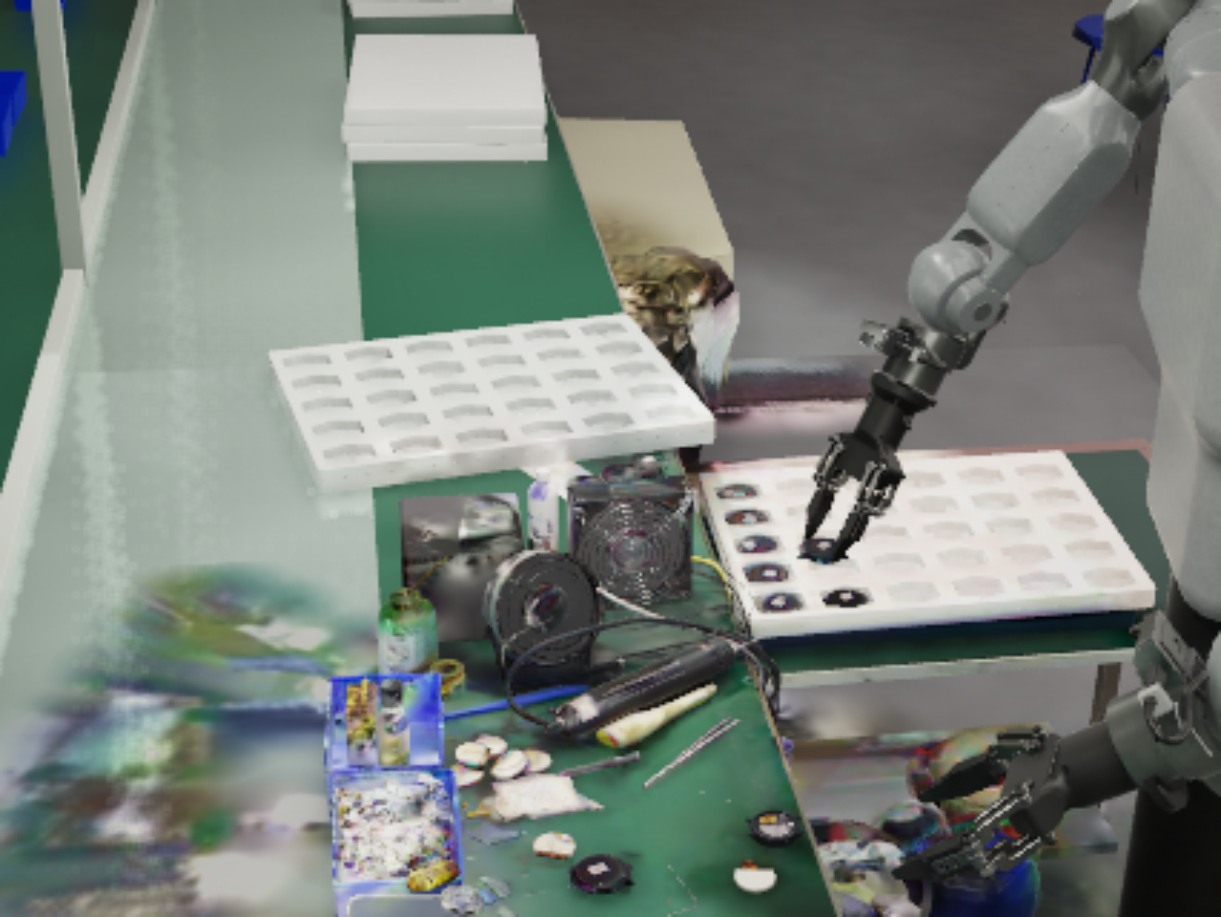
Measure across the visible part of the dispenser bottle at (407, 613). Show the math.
Physical span ≈ 5.4 cm
Edge pixels: (378, 610), (435, 617)
Span in pixels = √((435 - 378)² + (617 - 610)²) = 57 px
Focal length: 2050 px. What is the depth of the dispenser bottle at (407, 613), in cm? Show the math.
Distance from the camera = focal length × physical span / span in pixels = 2050 × 5.4 / 57 = 194.2 cm
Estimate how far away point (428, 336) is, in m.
2.61
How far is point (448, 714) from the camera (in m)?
1.90
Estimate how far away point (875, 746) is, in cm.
289.3
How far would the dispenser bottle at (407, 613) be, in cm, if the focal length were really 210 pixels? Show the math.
Distance from the camera = focal length × physical span / span in pixels = 210 × 5.4 / 57 = 19.9 cm
